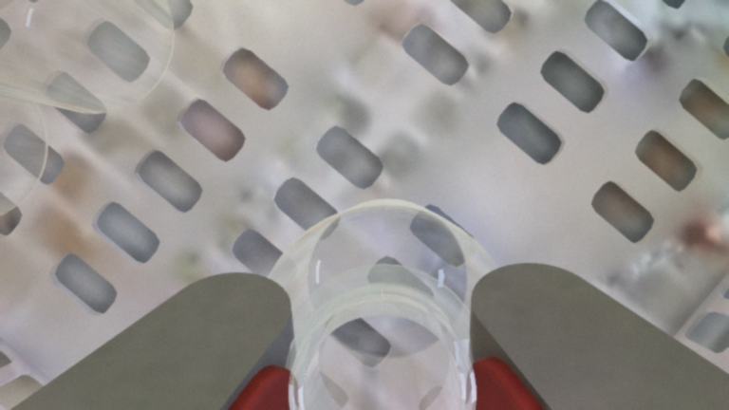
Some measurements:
**Measure the straight-line distance from point 657,130 to point 550,11. Answer in cm. Leave out the unit.**
5.5

**Please report the distance between the lens and point 252,165. Answer in cm. Leave out the unit.**
29.5

**More than 10 centimetres between the camera and point 550,11? Return a boolean.**
true

**What's the z-distance of point 444,154 from the camera? Answer in cm. Leave out the unit.**
29.4

**Give me the direct distance from point 252,165 to point 176,29. Answer in cm. Leave out the unit.**
5.3

